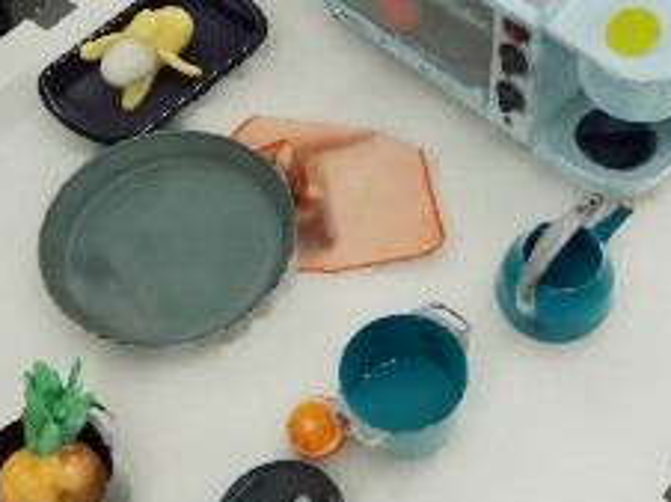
**Question:** At what distance from the camera does the teal pot at pixel (399, 405) appear? Use centimetres. Roughly is fine. Digits only.
**Answer:** 91

**Question:** The grey-green plate at pixel (206, 209) — depth? Use centimetres. Roughly is fine. Digits only.
**Answer:** 104

**Question:** does the orange cloth at pixel (348, 227) sit closer to the lens than the light blue toaster oven at pixel (642, 16) does
**Answer:** nope

**Question:** is the teal kettle at pixel (538, 265) closer than 40 cm to the camera
**Answer:** nope

**Question:** What is the direct line distance between the teal kettle at pixel (538, 265) and the light blue toaster oven at pixel (642, 16)? Use centimetres. Roughly is fine. Digits only.
**Answer:** 25

**Question:** How far back from the lens is the surface at (194, 319)? Use centimetres. Roughly is fine. Digits only.
**Answer:** 97

**Question:** If I'm looking through this camera, how far away is the surface at (467, 307)? Use centimetres. Roughly is fine. Digits only.
**Answer:** 96

**Question:** Judge whether the surface at (500, 289) lies more than 160 cm away from the camera.
**Answer:** nope

